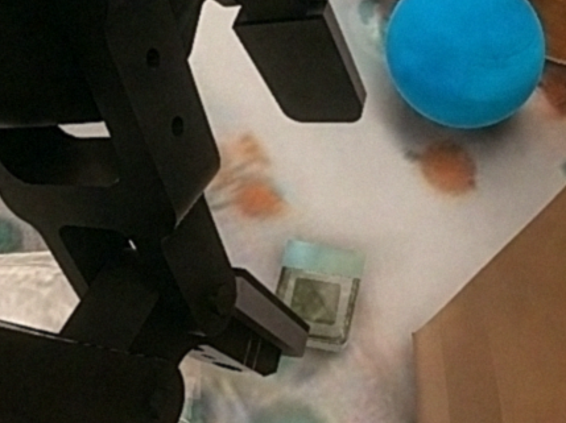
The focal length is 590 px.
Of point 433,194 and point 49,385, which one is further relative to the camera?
point 433,194

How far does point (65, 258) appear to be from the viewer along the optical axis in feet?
0.29

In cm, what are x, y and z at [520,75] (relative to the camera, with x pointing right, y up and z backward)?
(8.4, 4.9, -19.4)

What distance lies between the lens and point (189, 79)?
70mm

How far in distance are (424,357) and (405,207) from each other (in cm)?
6.5

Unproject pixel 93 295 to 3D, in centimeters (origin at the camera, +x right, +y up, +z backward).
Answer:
(-3.0, -1.3, -8.8)

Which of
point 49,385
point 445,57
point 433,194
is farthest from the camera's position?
point 433,194

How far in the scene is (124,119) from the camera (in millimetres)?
63

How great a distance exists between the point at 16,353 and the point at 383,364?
16.4cm

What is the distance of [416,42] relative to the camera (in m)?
0.20

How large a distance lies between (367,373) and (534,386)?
10.2cm

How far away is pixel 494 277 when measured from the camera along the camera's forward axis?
0.12 m

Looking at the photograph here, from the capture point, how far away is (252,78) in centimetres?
25.4

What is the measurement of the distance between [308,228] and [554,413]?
13.9 centimetres

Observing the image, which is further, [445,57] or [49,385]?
[445,57]

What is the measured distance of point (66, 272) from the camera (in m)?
0.09

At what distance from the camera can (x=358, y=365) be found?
0.20 metres
